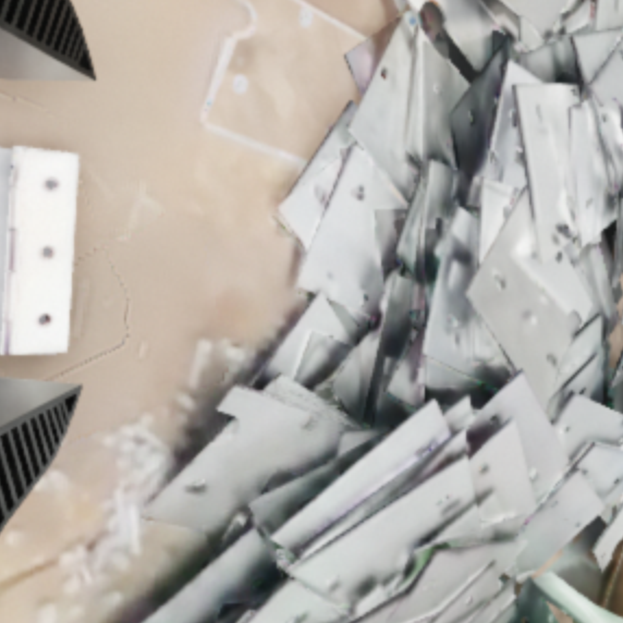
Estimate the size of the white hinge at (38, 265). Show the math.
Physical span ≈ 5.7 cm
Edges: (34, 352), (45, 150)
Apparent span = sqrt((45 - 34)^2 + (352 - 150)^2) = 202 px
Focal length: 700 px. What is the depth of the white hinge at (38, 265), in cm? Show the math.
Depth = focal length * physical span / apparent span = 700 * 5.7 / 202 = 19.8 cm
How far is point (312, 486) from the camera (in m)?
0.24
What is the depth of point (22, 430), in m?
0.15
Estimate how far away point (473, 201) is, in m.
0.27
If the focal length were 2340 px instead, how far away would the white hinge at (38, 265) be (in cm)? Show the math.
Depth = focal length * physical span / apparent span = 2340 * 5.7 / 202 = 66.0 cm
